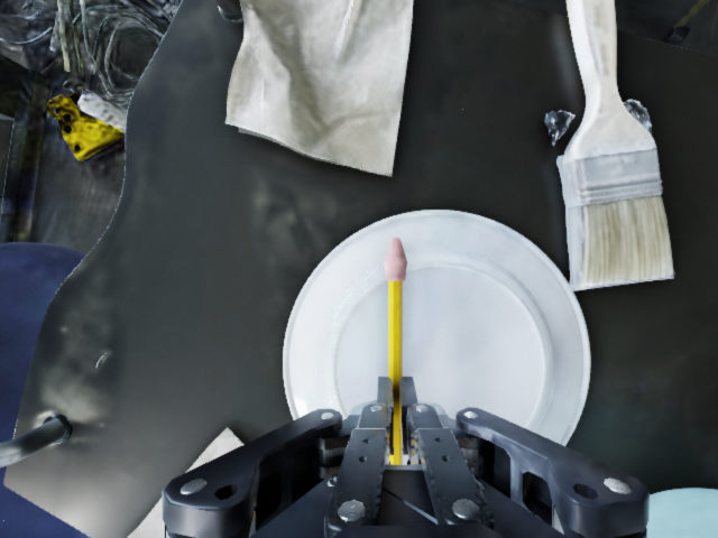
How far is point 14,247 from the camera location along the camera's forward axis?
1.687ft

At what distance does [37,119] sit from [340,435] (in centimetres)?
127.9

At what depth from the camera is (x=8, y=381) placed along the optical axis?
0.489m

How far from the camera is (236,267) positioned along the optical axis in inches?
8.09

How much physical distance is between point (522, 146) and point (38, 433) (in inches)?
13.31

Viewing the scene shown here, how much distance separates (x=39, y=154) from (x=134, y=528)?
1.153 meters

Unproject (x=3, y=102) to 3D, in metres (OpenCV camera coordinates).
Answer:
(-0.906, -0.430, 0.901)

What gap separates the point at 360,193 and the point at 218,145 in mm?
94

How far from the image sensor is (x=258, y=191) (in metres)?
0.203

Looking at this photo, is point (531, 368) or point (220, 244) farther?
point (220, 244)

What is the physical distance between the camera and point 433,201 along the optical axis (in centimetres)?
19.3

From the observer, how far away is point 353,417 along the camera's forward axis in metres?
0.132

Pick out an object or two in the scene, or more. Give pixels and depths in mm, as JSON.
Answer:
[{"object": "paint brush", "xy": [615, 246], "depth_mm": 170}]

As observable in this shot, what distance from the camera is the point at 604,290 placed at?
0.183 metres

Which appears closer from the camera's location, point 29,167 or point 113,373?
point 113,373

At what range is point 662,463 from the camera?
182 millimetres

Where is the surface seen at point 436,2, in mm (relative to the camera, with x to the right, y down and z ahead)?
(49, -164, 190)

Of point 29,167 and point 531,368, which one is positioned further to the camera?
point 29,167
